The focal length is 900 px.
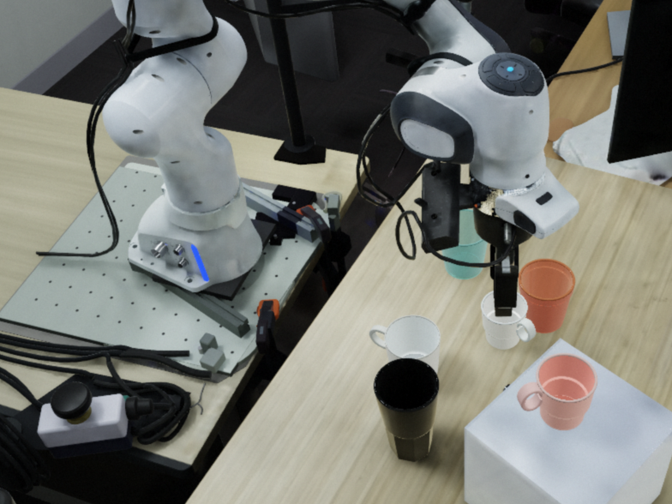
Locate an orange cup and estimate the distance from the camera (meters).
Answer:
(553, 297), 1.275 meters

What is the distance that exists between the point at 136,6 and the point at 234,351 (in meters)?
0.544

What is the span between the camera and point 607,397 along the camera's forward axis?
0.985 m

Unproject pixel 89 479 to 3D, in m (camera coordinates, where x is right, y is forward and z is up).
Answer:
(-0.533, 1.968, -0.492)

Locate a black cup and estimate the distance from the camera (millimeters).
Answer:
[401, 411], 1036 millimeters

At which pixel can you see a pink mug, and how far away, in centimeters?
(562, 388), 98.2 centimeters

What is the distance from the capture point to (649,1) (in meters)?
1.260

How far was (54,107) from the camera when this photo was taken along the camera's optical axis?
1.918m

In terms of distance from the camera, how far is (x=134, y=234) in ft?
5.261

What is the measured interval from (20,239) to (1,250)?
38mm

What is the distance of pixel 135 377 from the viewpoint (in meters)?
1.397

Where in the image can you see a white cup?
(422, 335)

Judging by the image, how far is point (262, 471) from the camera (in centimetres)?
115.1

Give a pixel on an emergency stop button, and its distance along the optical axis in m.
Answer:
(67,434), 1.249 m

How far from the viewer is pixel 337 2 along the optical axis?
1.511 metres

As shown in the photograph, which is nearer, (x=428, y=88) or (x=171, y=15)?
(x=428, y=88)

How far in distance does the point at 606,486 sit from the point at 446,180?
0.394 meters

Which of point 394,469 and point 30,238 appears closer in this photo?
point 394,469

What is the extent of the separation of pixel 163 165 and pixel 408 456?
53.4 cm

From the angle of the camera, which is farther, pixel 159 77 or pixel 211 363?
pixel 211 363

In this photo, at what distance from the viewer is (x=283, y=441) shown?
1.178 metres

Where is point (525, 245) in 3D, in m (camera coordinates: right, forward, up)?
(0.289, 1.374, 0.010)
